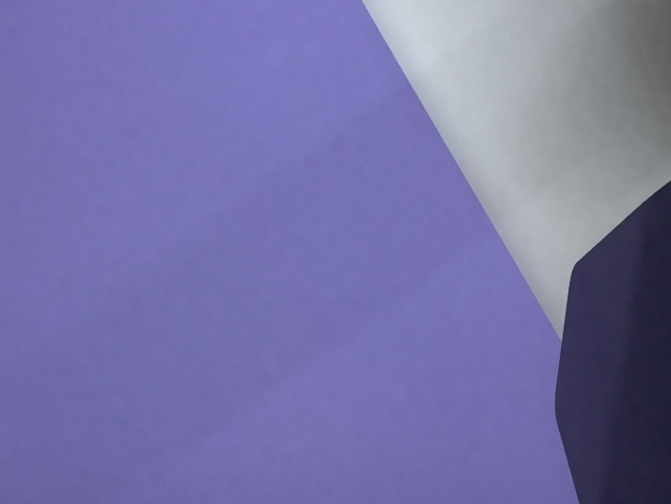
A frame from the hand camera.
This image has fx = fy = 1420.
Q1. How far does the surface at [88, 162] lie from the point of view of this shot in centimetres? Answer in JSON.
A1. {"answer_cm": 19.7}

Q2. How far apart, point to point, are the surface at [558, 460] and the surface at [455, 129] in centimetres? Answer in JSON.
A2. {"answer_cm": 4.9}

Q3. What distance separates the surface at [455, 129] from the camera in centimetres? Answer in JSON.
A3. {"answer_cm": 20.7}

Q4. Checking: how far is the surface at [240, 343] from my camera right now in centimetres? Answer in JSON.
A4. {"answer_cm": 19.5}

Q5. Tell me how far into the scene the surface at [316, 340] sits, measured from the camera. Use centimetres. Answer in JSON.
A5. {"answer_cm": 19.7}

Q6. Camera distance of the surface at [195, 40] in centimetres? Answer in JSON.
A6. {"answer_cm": 20.1}

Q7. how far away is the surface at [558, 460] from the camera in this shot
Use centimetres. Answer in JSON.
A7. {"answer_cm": 19.8}

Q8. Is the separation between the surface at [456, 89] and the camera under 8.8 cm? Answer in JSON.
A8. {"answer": false}

